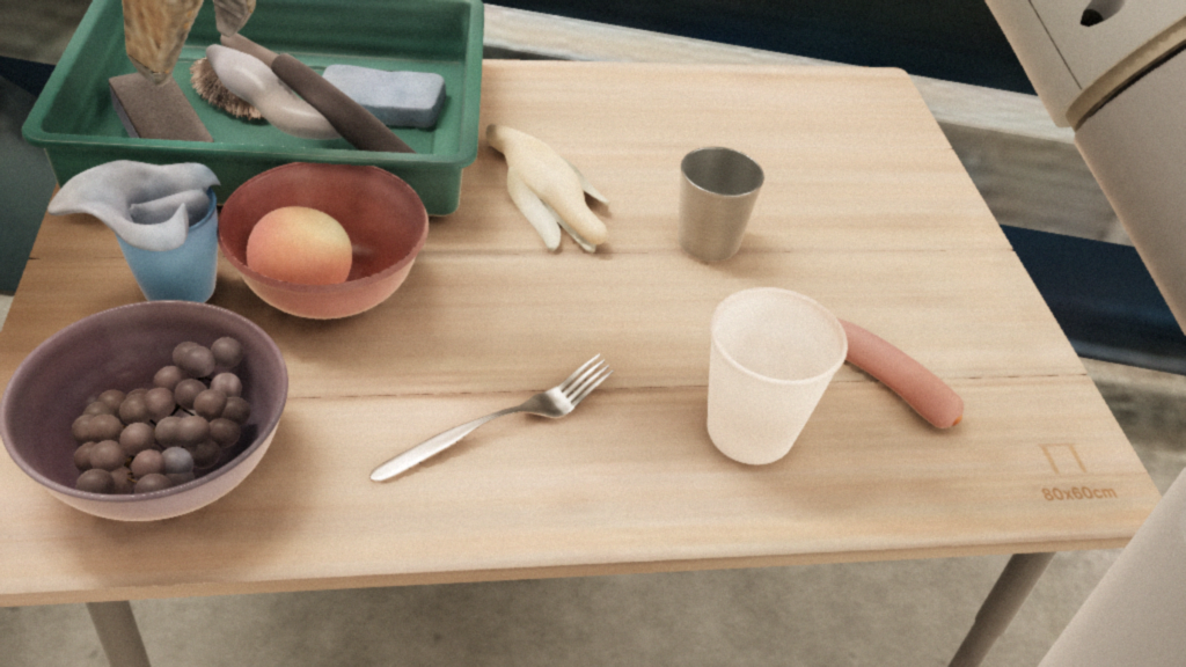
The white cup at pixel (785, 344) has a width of three inches.
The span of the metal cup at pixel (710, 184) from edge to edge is two inches.
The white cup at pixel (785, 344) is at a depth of thirty inches.
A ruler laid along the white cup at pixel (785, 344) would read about five inches.
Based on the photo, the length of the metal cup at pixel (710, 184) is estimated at four inches.
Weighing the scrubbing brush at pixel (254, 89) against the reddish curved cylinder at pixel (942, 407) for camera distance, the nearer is the reddish curved cylinder.
